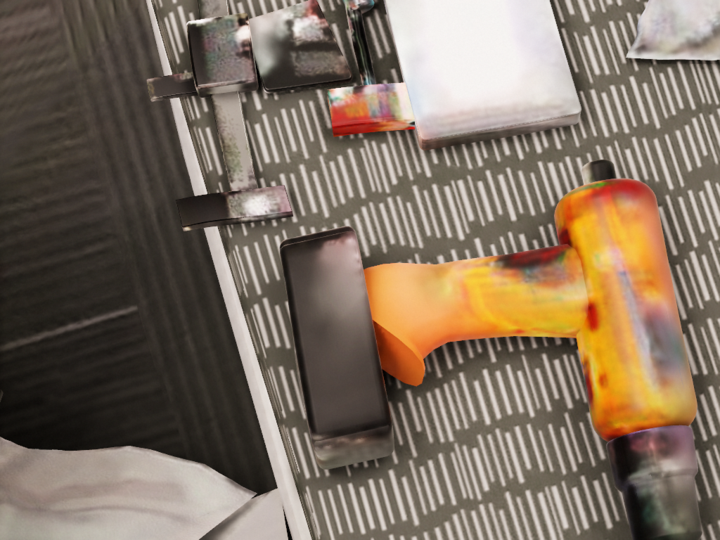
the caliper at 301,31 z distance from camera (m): 1.41
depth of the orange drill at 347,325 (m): 1.30
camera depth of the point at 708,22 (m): 1.40
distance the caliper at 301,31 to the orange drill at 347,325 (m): 0.19
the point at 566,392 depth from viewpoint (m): 1.36
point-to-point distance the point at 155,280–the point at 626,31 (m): 0.65
